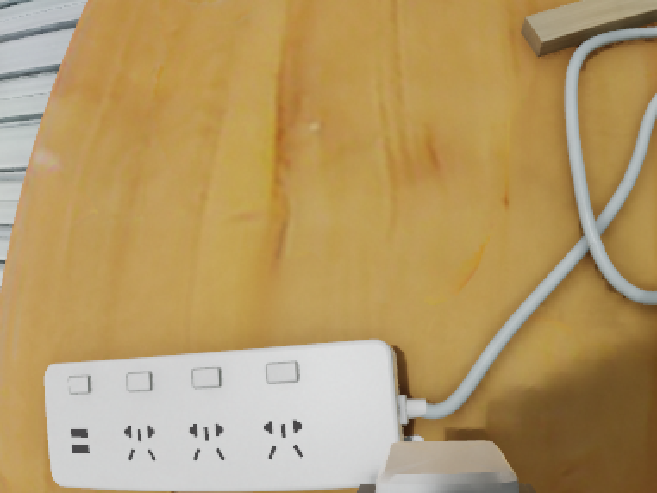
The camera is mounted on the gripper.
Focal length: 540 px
As far as I can tell, the point at (193,414) is 0.265 metres from the camera.
When the point at (409,455) and the point at (545,14) are compared by camera distance, the farther is the point at (545,14).
Seen from the camera, the point at (135,385) lies at a depth of 0.274 metres.
As far as I can tell, the white power strip at (119,424) is 0.272 metres from the camera.
Looking through the camera, the point at (507,486) is about 0.119 metres away.
Measured point to point, the white power strip at (119,424) and the point at (149,369) are 0.036 metres apart.
